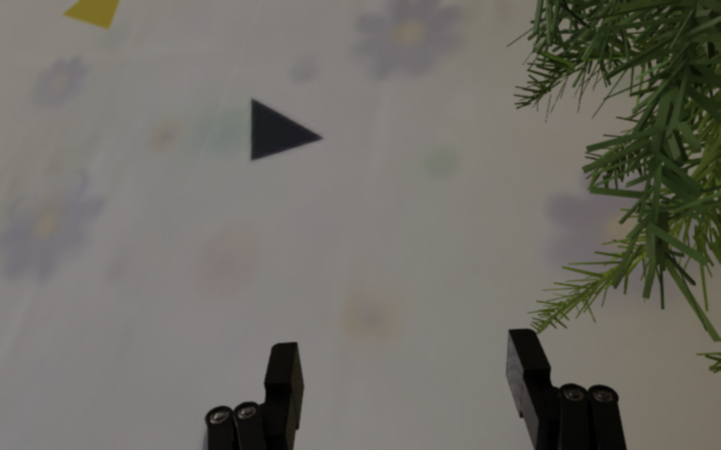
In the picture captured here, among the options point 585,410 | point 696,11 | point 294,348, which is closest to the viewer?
point 696,11

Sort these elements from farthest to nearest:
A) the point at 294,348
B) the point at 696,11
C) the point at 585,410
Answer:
the point at 294,348 > the point at 585,410 > the point at 696,11

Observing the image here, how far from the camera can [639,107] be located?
0.100 m

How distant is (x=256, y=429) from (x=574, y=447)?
3.04 inches

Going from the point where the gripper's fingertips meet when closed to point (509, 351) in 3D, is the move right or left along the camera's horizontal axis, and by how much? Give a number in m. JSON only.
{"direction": "right", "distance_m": 0.032}

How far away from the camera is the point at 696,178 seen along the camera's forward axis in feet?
0.386

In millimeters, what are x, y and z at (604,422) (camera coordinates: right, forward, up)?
(59, 139, -48)

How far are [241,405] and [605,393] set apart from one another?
0.312 feet

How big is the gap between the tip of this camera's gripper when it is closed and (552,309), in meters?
0.052

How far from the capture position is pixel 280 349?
0.564 ft

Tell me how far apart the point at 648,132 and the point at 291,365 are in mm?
113

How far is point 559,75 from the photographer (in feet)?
0.524

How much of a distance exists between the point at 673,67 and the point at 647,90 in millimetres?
60

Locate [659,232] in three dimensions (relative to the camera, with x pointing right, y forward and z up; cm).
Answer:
(5.3, 10.0, -0.1)

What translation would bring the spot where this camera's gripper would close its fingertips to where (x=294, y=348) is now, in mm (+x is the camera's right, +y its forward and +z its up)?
(-33, -3, 6)

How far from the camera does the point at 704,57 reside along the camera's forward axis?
116mm

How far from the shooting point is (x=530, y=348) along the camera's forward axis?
164mm

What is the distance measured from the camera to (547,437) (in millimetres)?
147

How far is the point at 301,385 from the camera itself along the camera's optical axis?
0.177m

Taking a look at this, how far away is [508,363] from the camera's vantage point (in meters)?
0.175

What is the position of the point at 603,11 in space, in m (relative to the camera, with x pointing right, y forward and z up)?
(0.060, 0.141, 0.053)

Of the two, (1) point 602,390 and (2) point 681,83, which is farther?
(1) point 602,390

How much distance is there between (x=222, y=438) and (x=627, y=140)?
0.115 meters

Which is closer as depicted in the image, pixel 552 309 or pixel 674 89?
pixel 674 89

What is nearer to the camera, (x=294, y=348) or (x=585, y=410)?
(x=585, y=410)
